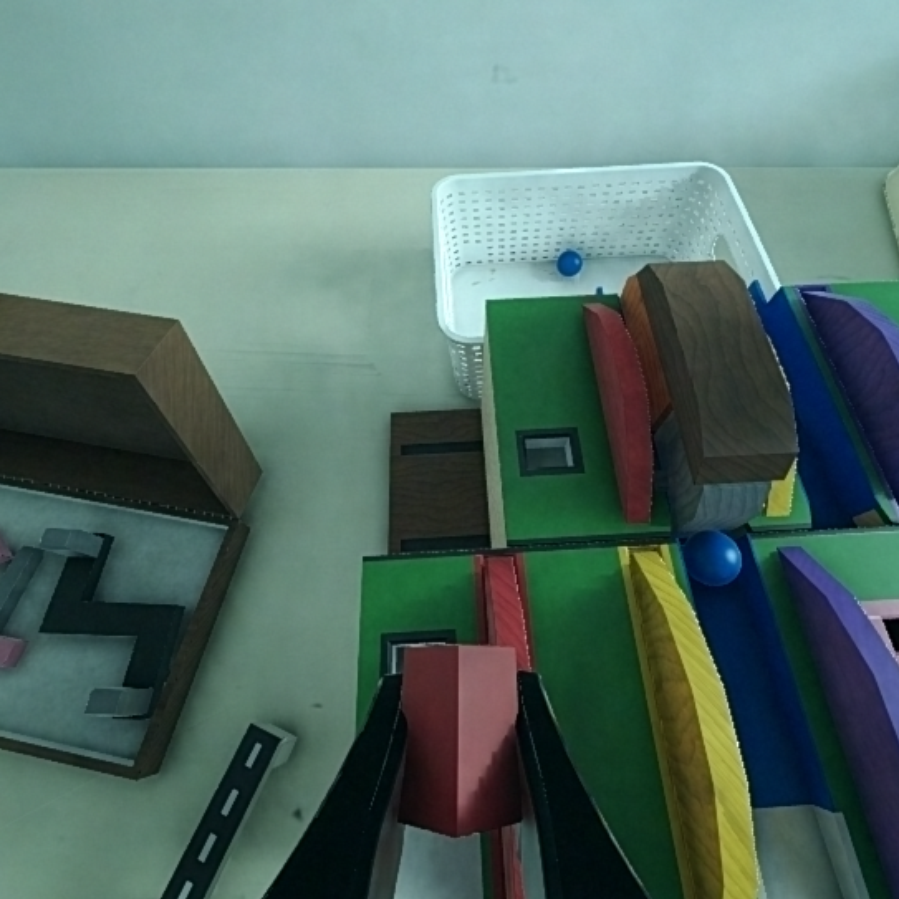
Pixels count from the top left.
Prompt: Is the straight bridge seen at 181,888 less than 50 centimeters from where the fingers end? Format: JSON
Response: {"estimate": true}

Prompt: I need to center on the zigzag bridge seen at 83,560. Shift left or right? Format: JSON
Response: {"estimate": "left"}

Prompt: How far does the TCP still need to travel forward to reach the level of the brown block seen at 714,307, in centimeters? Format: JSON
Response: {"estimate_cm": 11.5}

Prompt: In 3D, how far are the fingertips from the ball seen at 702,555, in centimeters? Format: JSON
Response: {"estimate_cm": 12.5}

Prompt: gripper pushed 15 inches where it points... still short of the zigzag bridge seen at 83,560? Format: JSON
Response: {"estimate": false}

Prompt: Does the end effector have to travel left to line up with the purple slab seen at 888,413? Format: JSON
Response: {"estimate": false}

